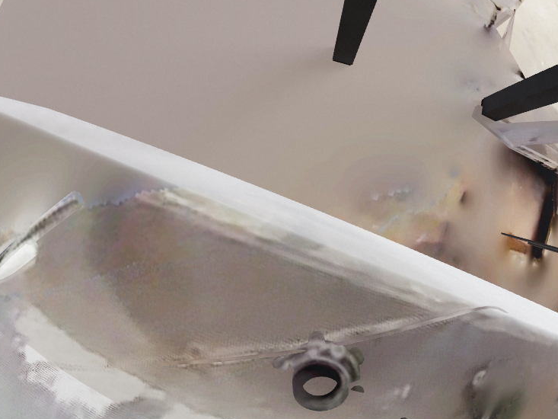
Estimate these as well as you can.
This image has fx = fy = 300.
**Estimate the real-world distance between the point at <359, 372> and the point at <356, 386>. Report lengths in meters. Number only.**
0.014

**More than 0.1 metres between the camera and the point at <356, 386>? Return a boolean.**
true

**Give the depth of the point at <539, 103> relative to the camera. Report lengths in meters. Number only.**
0.464

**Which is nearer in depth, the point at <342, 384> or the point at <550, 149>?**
point at <342, 384>

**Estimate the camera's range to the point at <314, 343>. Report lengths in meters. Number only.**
0.220

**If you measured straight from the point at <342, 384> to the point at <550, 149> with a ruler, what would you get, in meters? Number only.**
1.012

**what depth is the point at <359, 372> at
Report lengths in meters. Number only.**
0.222

